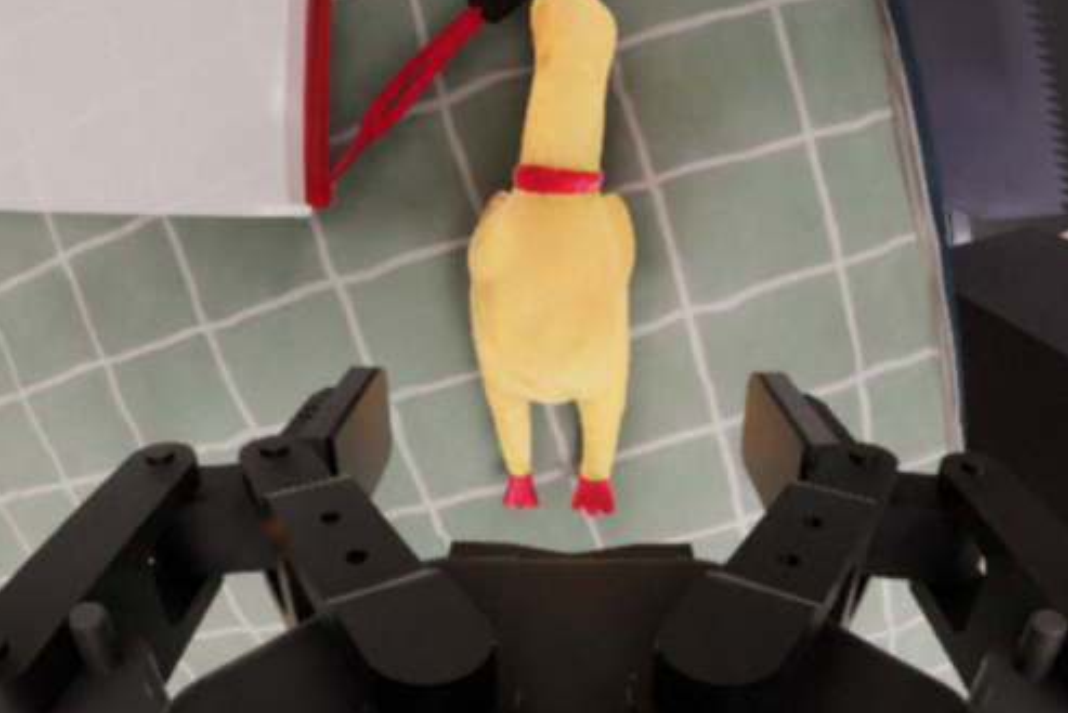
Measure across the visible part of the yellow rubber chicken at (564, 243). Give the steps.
Actual size ≈ 4.2 cm
Endpoints: (472, 238), (634, 247)
Apparent size = √((634 - 472)² + (247 - 238)²) = 162 px
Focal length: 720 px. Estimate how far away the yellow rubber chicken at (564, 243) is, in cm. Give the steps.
Depth = focal length × actual size / apparent size = 720 × 4.2 / 162 = 18.7 cm
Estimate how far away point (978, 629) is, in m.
0.081
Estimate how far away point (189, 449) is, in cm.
10.1
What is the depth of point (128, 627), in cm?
7.2
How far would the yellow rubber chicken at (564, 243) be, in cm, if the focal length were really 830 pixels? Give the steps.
Depth = focal length × actual size / apparent size = 830 × 4.2 / 162 = 21.5 cm
